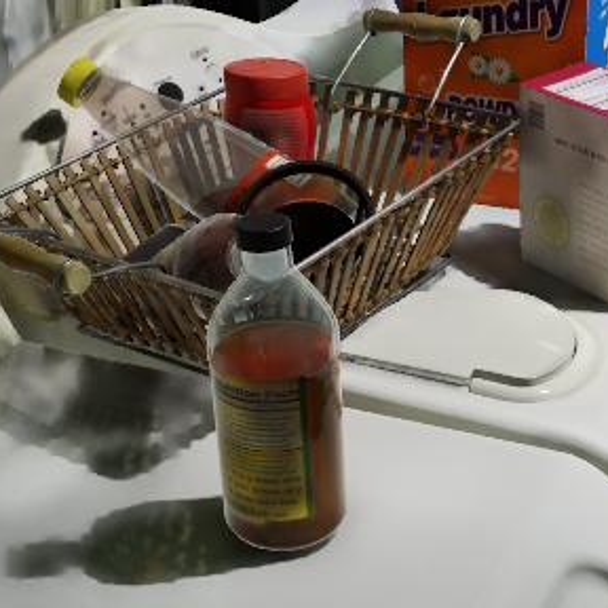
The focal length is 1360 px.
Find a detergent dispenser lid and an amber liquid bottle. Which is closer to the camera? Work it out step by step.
Detergent dispenser lid: pixel (476, 326), depth ≈ 94.6 cm
Amber liquid bottle: pixel (273, 414), depth ≈ 70.9 cm
Comparison: 70.9 < 94.6
Closer: amber liquid bottle
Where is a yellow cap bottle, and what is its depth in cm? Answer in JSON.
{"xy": [178, 136], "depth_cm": 97.9}
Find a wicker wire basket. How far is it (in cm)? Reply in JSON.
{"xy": [427, 248], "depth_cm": 98.8}
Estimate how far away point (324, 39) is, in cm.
137.6
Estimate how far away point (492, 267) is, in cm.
105.2
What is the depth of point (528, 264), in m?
1.05
